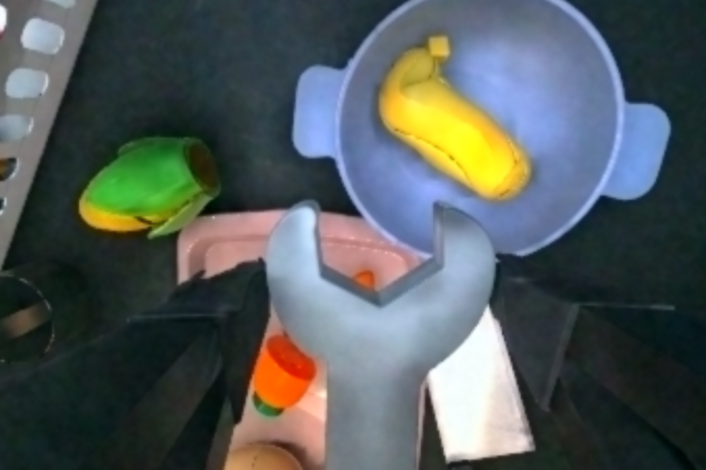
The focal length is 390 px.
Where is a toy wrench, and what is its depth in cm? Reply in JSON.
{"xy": [353, 325], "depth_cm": 7.9}
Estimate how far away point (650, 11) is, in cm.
20.0
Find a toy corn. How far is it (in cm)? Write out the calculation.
Location: (161, 181)
Endpoints: (87, 203), (189, 166)
Size in pixels = √((189 - 87)² + (203 - 166)²) = 109 px
True size ≈ 5.5 cm
Distance from the camera = focal length · true size / size in pixels = 390 · 5.5 / 109 = 19.7 cm
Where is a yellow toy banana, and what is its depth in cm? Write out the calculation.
Location: (446, 136)
Endpoints: (400, 59), (498, 199)
Size in pixels = √((498 - 400)² + (199 - 59)²) = 171 px
True size ≈ 8.4 cm
Distance from the camera = focal length · true size / size in pixels = 390 · 8.4 / 171 = 19.2 cm
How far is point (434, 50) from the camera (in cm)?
18.4
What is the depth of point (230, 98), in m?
0.23
